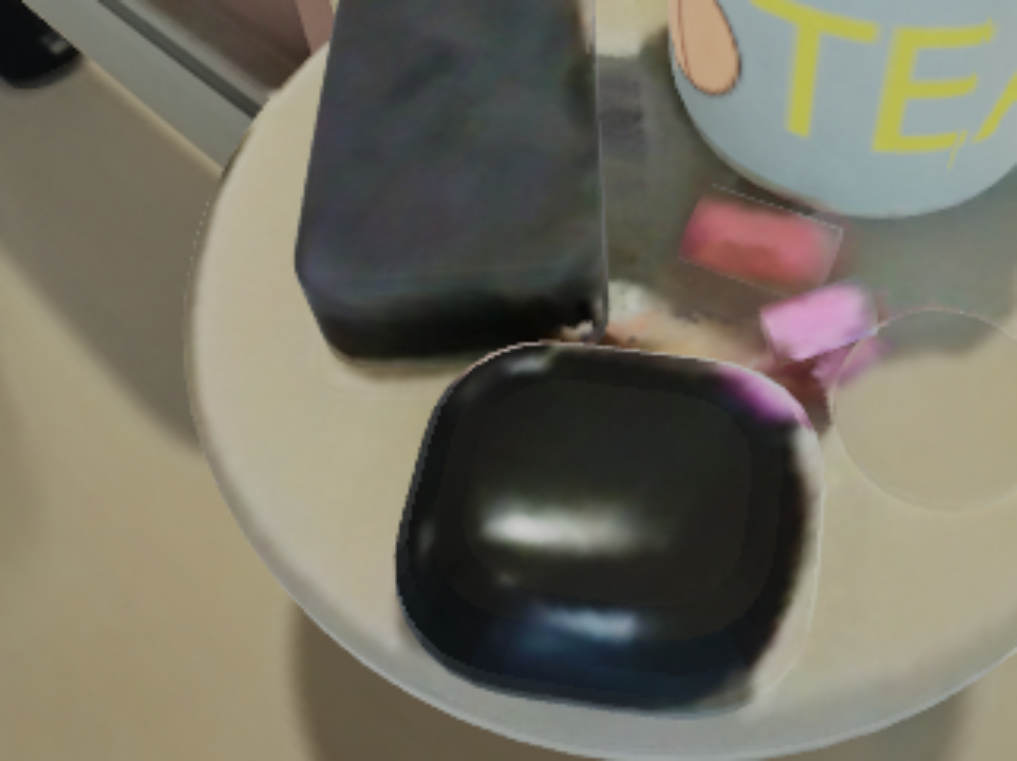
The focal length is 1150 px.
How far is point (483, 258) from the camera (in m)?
0.17
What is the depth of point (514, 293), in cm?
17.5
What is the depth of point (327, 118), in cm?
19.4
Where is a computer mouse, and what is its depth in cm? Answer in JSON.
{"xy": [647, 604], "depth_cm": 14.0}
